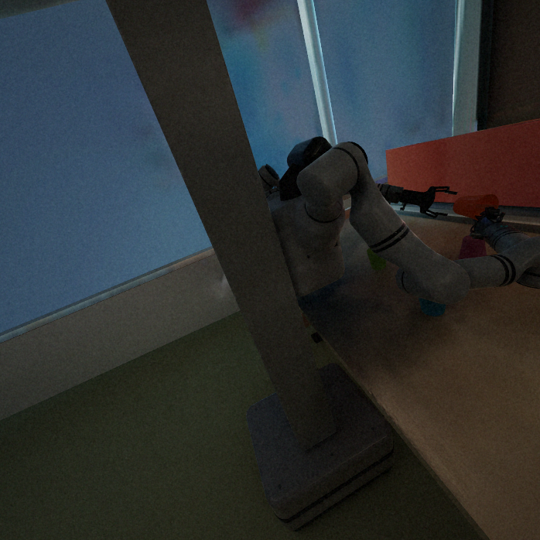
(1) Compute the norm of the vector from the point at <191, 22> to the point at <141, 11>. (Unit: millimeters) Number only.
Solution: 75
(2) Depth estimate for the point at <164, 42>, please. (Unit: millimeters) Number only.
Solution: 362
(3) What's the 3D distance the point at <242, 229> to the point at <216, 211> (millimeters)? Number only.
Solution: 70
(4) Find which of the point at <141, 11> and the point at <285, 193> lies farther from the camera.
Solution: point at <285, 193>
(5) what is distance of the point at <298, 502> to the camera
(Unit: millimeters) Number only.
Solution: 804
(6) Find the distance between the point at <216, 211> and the camera. (Unit: millimeters) Number only.
Solution: 478
(7) Give the depth of the point at <242, 229> relative to the camera. (Unit: millimeters) Number only.
Solution: 510
